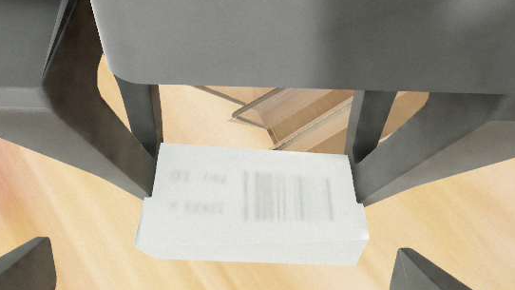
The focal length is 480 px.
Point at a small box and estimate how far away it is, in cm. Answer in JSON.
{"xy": [279, 201], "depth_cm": 12.3}
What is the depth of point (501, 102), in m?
0.062
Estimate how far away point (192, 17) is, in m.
0.055
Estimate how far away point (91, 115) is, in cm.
8.1
